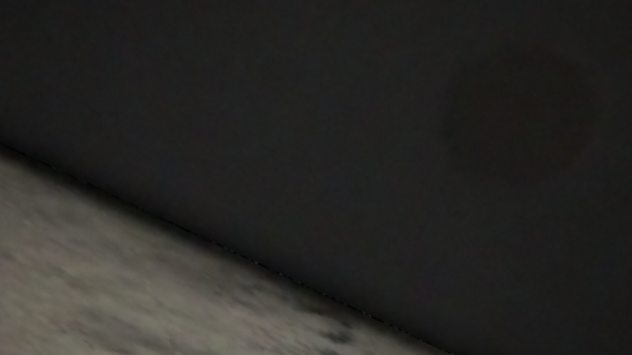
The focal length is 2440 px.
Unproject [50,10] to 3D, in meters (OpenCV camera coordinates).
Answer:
(-0.032, -0.020, 0.297)

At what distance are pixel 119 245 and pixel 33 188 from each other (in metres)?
0.013

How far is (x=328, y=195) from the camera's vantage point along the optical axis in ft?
1.032

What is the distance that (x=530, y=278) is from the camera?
1.067ft

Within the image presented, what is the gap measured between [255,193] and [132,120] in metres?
0.019

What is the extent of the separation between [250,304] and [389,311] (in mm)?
26

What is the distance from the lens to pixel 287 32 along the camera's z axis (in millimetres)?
303

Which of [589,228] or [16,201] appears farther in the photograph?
[589,228]

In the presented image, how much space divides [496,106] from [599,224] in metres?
0.024

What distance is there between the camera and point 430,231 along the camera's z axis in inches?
12.58

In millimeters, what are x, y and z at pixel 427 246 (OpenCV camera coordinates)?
(15, 9, 321)

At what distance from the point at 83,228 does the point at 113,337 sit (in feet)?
0.098

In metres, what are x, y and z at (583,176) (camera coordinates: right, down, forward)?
(0.035, 0.000, 0.319)

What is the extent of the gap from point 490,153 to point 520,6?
2.1 centimetres

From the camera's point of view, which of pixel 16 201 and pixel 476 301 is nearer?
pixel 16 201

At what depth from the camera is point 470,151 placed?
0.315 metres

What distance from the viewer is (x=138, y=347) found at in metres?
0.271

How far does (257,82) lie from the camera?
12.03 inches

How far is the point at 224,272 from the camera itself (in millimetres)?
311

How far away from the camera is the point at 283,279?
0.321m

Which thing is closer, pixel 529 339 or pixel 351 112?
pixel 351 112
